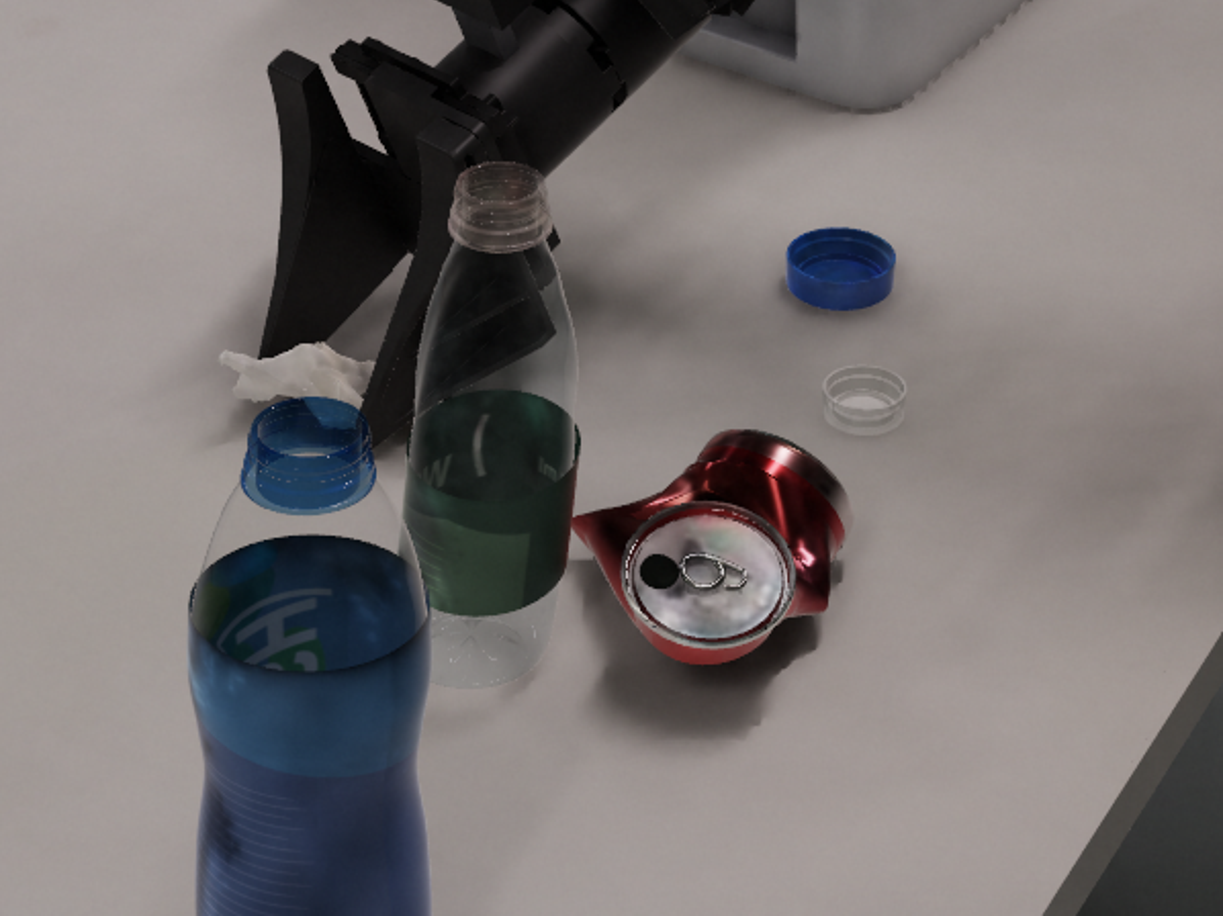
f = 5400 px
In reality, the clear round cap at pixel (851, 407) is 0.1 feet wide.
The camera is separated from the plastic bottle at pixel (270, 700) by 5.1 feet.
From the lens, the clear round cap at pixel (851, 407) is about 6.3 feet away.
